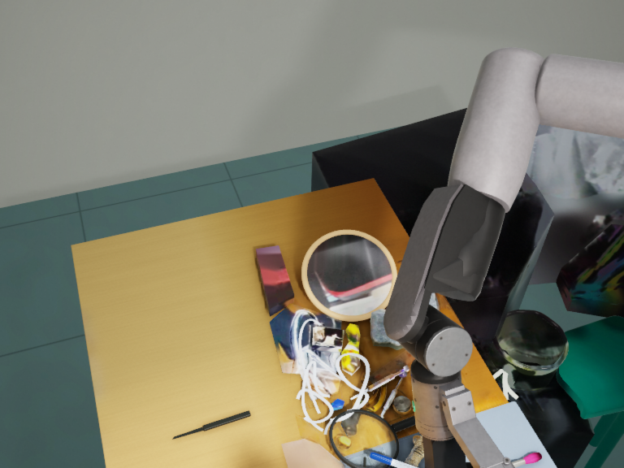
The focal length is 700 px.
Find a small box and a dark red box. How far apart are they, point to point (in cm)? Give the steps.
Small box: at (323, 336), depth: about 110.0 cm
Dark red box: at (272, 284), depth: about 117.0 cm
Difference in the image plane: about 11.4 cm
Depth difference = 117.0 - 110.0 = 7.0 cm
Total distance = sqrt(difference in the image plane^2 + depth difference^2) = sqrt(11.4^2 + 7.0^2) = 13.4 cm
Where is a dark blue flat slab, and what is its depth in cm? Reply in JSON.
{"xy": [289, 331], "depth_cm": 112.4}
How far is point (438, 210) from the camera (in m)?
0.777
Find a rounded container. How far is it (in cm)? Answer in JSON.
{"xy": [531, 331], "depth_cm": 154.2}
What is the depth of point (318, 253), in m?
1.179
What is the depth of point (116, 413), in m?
1.017
